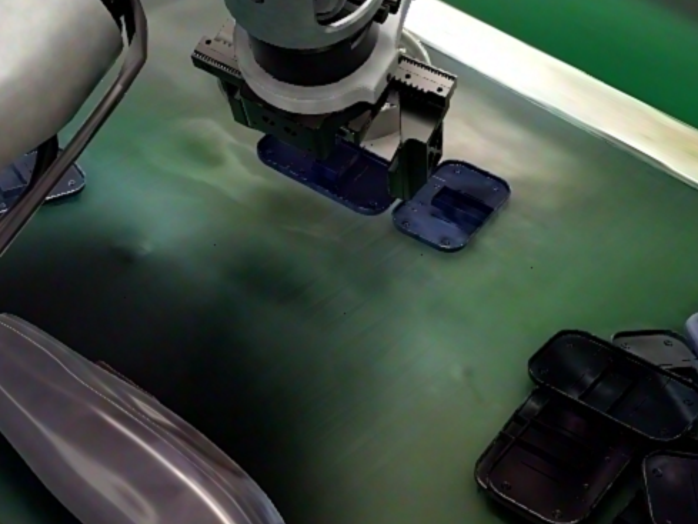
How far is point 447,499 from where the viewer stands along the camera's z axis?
1.501 ft

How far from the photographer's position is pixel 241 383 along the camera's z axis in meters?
0.487

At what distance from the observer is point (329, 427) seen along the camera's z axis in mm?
476

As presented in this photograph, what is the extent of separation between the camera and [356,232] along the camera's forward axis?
570mm

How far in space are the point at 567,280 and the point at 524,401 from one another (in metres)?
0.091

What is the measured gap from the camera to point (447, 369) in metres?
0.510

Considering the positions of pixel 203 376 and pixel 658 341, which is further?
pixel 658 341

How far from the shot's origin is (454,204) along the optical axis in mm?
593

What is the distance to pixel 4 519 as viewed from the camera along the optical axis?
0.422 m

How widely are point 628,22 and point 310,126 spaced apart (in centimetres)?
39.1

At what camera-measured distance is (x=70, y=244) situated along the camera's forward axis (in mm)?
536

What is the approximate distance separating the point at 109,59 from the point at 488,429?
0.236m

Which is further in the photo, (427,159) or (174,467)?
(427,159)

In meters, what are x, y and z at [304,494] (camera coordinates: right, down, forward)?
(-0.017, 0.089, 0.449)

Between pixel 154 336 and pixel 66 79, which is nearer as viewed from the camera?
pixel 66 79

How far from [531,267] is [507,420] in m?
0.103

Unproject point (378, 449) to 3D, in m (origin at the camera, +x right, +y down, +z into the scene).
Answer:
(0.012, 0.075, 0.471)
